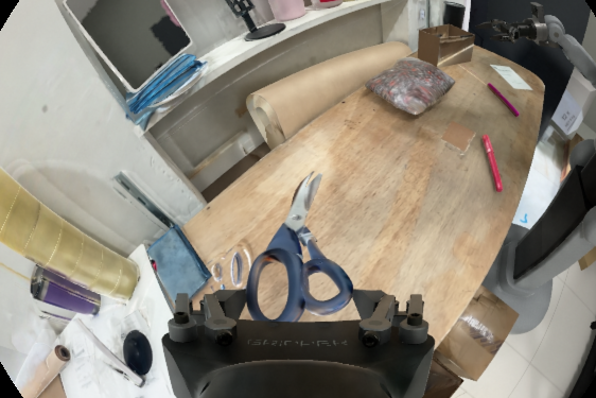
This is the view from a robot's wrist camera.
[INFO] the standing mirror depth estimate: 9.0 inches
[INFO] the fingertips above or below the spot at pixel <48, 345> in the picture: above
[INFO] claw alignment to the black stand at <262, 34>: 3.0 inches left; 16.1 inches up
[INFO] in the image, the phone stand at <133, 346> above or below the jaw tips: below
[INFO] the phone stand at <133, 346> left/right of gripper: left
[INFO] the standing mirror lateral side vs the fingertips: left
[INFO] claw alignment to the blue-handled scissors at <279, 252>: 0.7 inches left; 1.2 inches up
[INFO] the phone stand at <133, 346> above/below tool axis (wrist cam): 7.3 inches down
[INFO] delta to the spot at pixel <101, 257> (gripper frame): 14.0 inches left; 0.7 inches down; 5.2 inches forward
